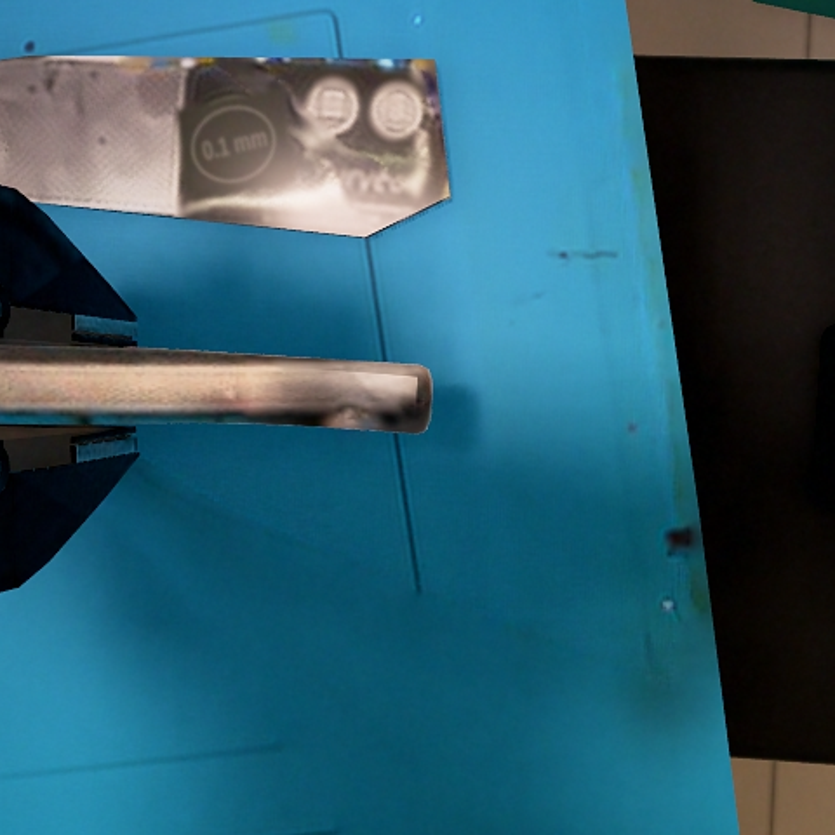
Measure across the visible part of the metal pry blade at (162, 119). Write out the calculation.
Physical size ≈ 3.3 cm
Opposite edges: (162, 217), (163, 57)
Apparent size = √((163 − 162)² + (217 − 57)²) = 160 px
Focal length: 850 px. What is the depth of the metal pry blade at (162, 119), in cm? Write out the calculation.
Distance = focal length × physical size ÷ apparent size = 850 × 3.3 ÷ 160 = 17.5 cm
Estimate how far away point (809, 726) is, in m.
0.691
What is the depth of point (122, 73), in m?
0.177
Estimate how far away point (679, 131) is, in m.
0.684
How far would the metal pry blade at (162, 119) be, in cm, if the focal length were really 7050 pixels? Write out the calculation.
Distance = focal length × physical size ÷ apparent size = 7050 × 3.3 ÷ 160 = 145.4 cm
